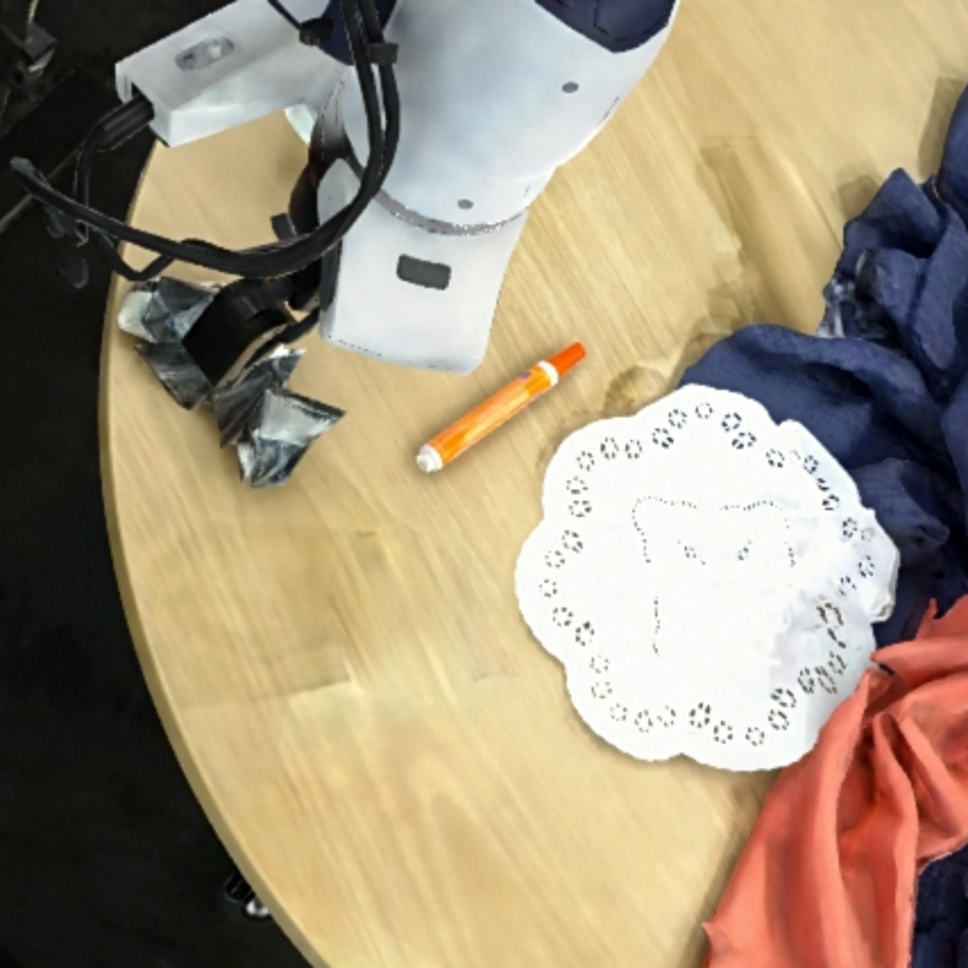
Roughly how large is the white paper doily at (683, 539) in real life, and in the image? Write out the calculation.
True span ≈ 22.3 cm
Edges: (609, 419), (811, 749)
Apparent span = √((811 − 609)² + (749 − 419)²) = 387 px
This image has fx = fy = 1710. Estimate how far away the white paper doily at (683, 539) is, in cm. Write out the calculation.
Distance = focal length × true span ÷ apparent span = 1710 × 22.3 ÷ 387 = 98.5 cm
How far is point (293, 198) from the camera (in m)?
0.72
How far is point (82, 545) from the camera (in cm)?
164.2
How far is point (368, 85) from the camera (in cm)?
55.5
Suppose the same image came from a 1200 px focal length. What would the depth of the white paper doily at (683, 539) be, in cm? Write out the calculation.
Distance = focal length × true span ÷ apparent span = 1200 × 22.3 ÷ 387 = 69.1 cm
